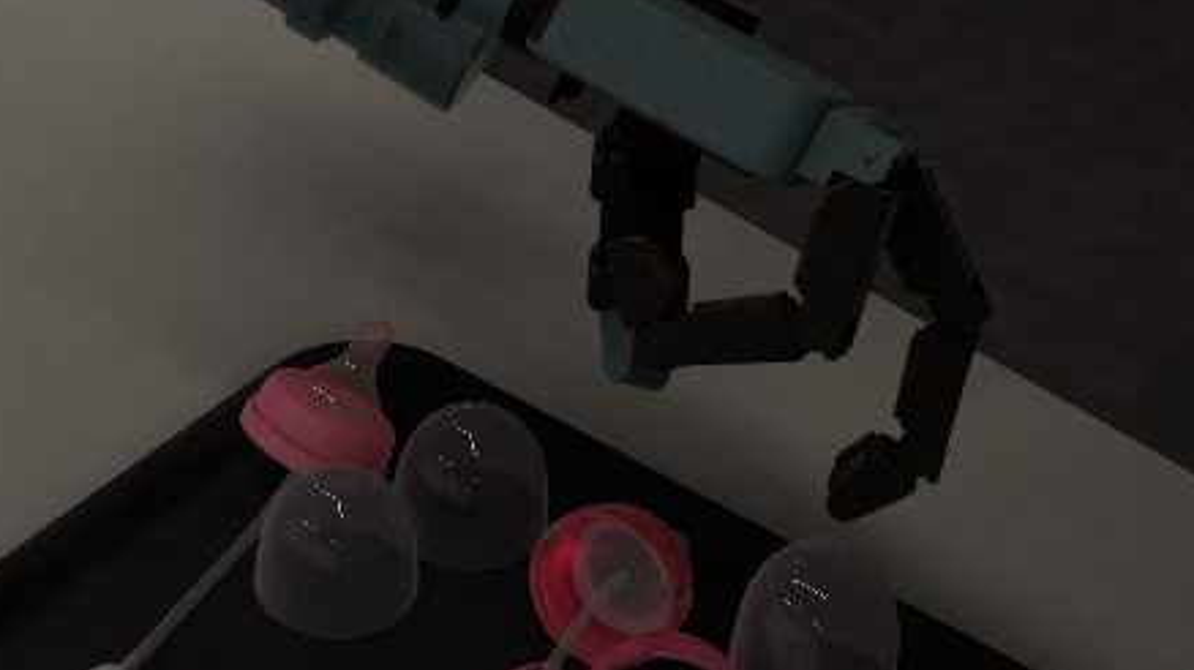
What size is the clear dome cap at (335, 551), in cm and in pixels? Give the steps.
Actual size: about 6.4 cm
Edges: (335, 463), (335, 640)
Apparent size = 640 - 463 = 177 px
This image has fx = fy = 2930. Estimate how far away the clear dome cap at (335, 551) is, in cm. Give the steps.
Depth = focal length * actual size / apparent size = 2930 * 6.4 / 177 = 105.9 cm
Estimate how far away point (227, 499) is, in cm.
112.2
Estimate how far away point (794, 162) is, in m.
0.84
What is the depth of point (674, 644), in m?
1.00
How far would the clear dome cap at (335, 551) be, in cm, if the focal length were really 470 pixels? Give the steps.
Depth = focal length * actual size / apparent size = 470 * 6.4 / 177 = 17.0 cm
